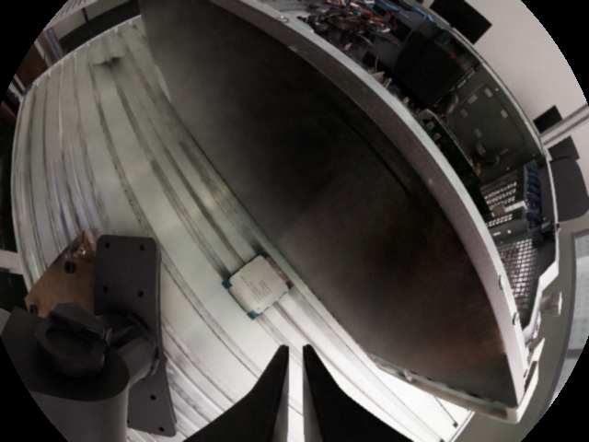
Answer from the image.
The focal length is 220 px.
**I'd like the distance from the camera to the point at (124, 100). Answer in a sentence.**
Seen from the camera, the point at (124, 100) lies at a depth of 8.7 inches.

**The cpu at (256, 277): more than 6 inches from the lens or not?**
Yes

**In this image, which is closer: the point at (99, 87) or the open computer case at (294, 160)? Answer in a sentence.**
Of the two, the point at (99, 87) and the open computer case at (294, 160), the one nearest the camera is the open computer case at (294, 160).

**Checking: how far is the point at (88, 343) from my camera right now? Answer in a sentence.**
From where the picture was taken, the point at (88, 343) is about 2.2 inches away.

